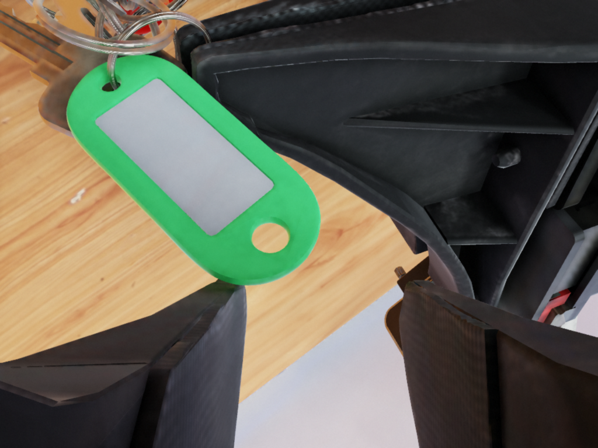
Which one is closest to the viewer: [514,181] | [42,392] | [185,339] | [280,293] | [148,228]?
[42,392]

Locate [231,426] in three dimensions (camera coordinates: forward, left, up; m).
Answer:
(0.098, 0.010, -0.030)

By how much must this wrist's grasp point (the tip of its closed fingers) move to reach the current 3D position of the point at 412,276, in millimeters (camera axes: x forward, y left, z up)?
(149, -40, -14)

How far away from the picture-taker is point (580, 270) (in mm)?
174

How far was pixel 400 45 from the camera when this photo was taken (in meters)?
0.116

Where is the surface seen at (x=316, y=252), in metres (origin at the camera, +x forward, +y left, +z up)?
(0.559, -0.015, -0.025)

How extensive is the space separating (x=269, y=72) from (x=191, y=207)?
3.3cm

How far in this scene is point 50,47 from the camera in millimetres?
120

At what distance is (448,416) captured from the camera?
0.275 feet

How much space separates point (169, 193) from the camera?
101 millimetres

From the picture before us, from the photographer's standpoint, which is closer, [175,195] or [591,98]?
[175,195]

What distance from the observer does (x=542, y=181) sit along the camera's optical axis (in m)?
0.151

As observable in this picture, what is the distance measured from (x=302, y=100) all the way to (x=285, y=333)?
1.662 feet

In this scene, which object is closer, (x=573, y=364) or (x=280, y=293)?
(x=573, y=364)

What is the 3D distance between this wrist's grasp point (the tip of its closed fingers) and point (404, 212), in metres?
0.049

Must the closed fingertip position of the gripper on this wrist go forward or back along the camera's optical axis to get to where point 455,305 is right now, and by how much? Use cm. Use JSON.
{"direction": "back", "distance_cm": 2.5}

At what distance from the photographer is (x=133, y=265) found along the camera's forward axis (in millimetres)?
430

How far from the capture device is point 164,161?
0.104 metres

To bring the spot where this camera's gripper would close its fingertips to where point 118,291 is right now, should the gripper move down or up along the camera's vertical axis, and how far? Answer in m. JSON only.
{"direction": "down", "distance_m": 0.038}

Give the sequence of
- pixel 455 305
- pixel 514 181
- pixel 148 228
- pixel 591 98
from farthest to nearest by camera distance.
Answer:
pixel 148 228 > pixel 514 181 > pixel 591 98 > pixel 455 305

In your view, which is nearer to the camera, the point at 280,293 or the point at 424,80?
the point at 424,80

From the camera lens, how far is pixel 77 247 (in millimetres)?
391

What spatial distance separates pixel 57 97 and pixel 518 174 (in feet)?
0.344

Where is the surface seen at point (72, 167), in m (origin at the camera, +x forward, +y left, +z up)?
(0.352, 0.121, 0.030)

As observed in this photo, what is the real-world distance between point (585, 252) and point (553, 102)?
0.046 metres

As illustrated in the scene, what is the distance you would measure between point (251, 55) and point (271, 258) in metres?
0.038
